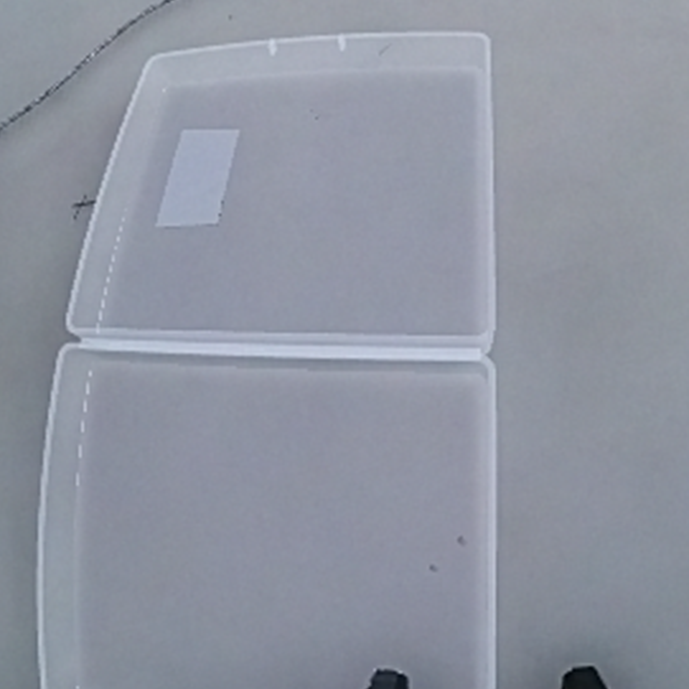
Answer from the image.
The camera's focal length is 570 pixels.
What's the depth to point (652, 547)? 11.0 cm
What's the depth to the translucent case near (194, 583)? 12.6 cm
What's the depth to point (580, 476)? 11.8 cm
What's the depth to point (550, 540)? 11.6 cm
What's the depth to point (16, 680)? 13.0 cm
